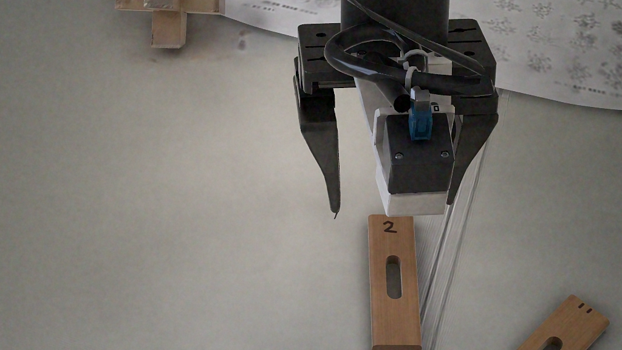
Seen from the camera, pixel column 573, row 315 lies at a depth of 68.6 cm.
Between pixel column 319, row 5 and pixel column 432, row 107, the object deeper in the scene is pixel column 319, row 5.
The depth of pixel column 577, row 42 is 83.6 cm.
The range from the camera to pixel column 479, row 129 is 64.5 cm.
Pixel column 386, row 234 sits 72.2 cm from the camera.
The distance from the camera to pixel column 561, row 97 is 80.2 cm.
